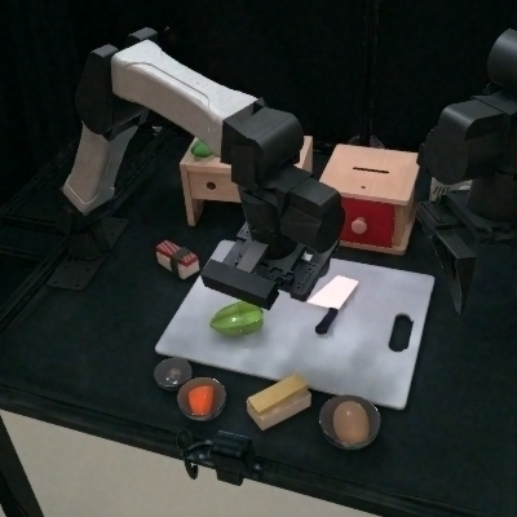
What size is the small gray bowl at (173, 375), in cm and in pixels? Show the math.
Real span ~ 5.0 cm
Edge pixels: (154, 374), (190, 374)
Span in the image = 190 - 154 = 36 px
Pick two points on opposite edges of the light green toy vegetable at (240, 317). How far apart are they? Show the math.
Real span ~ 7.4 cm
Edge pixels: (211, 317), (263, 317)
Span in the image = 263 - 211 = 52 px
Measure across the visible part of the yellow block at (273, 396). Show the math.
Real span ~ 8.0 cm
Edge pixels: (252, 408), (304, 379)
Span in the image = sqrt((304 - 252)**2 + (408 - 379)**2) = 60 px
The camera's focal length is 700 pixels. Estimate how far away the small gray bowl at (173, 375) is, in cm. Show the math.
Distance = focal length * real span / span in the image = 700 * 5.0 / 36 = 97.2 cm
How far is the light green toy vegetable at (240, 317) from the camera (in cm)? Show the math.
Distance = focal length * real span / span in the image = 700 * 7.4 / 52 = 99.6 cm
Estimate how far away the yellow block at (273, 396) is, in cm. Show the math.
Distance = focal length * real span / span in the image = 700 * 8.0 / 60 = 93.3 cm
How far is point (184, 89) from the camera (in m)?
0.780
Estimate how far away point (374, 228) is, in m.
1.125
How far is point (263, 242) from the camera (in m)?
0.833
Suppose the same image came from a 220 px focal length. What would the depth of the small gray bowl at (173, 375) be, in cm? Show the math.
Distance = focal length * real span / span in the image = 220 * 5.0 / 36 = 30.6 cm
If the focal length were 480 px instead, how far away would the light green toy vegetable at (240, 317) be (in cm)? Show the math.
Distance = focal length * real span / span in the image = 480 * 7.4 / 52 = 68.3 cm
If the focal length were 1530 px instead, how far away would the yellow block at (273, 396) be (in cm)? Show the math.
Distance = focal length * real span / span in the image = 1530 * 8.0 / 60 = 204.0 cm
